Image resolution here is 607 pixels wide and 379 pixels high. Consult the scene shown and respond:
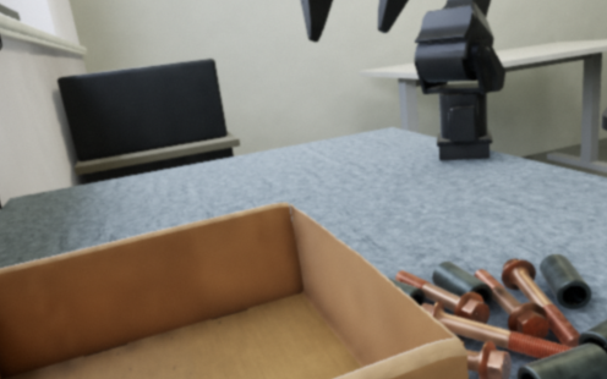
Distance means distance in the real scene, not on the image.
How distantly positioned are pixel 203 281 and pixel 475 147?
407 millimetres

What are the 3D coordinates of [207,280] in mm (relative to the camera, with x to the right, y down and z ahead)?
(-58, 55, 307)

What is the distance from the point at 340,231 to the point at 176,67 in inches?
41.68

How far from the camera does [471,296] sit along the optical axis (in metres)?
0.267

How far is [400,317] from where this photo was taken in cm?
19.8

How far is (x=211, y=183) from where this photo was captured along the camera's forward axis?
2.147ft

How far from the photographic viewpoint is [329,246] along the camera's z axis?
0.868 ft

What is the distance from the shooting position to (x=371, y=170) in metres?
0.619

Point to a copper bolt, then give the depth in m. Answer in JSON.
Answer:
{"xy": [493, 362], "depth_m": 0.218}

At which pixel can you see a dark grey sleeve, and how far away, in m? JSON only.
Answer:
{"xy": [559, 374], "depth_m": 0.204}

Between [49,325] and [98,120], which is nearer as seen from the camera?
[49,325]

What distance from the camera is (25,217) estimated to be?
613 mm

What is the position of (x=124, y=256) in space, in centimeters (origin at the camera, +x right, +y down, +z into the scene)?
(-10.1, 3.8, 28.7)

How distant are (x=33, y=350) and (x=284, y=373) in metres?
0.143

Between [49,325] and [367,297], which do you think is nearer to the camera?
[367,297]

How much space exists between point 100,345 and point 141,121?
45.08 inches

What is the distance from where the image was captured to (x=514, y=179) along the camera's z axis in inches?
20.24

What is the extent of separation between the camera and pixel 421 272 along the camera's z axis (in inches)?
13.51

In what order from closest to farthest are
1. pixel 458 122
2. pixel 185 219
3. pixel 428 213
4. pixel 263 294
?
pixel 263 294 < pixel 428 213 < pixel 185 219 < pixel 458 122
